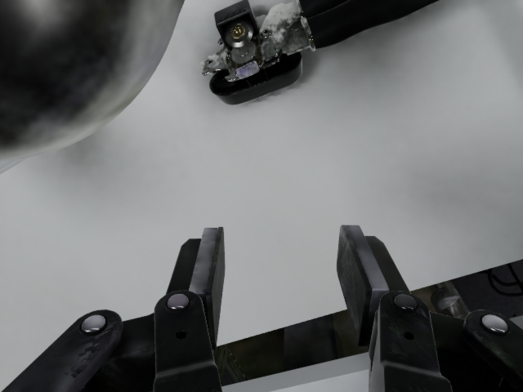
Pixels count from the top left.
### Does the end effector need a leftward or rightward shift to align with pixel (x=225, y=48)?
left

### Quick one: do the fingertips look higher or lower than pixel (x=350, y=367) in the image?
higher

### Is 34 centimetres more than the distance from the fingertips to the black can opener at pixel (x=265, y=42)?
yes

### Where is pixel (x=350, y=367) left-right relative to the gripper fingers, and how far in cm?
9.5 centimetres right

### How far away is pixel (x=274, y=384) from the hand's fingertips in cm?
approx. 36.8 centimetres

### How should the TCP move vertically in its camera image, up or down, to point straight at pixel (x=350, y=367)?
down

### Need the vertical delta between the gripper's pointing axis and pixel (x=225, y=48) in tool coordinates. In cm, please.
5.9 centimetres up

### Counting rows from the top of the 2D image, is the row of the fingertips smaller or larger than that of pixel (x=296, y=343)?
smaller

